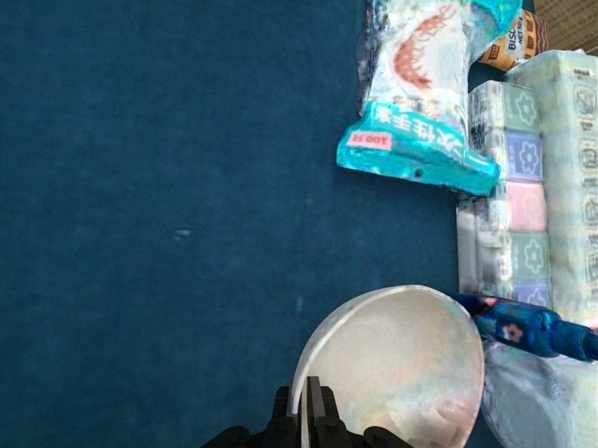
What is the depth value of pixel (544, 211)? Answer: 11.6 in
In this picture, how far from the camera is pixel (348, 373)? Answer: 7.1 in
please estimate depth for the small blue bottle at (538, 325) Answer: 8.2 in
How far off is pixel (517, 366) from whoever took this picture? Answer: 10.0 in
